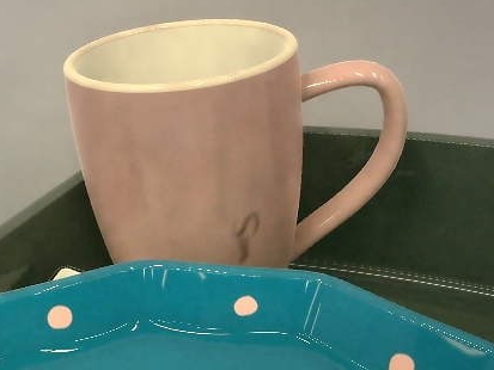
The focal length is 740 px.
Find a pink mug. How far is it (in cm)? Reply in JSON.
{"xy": [232, 171], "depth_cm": 23.7}
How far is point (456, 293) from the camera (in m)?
0.299
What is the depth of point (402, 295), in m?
0.303
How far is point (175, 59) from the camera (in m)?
0.301
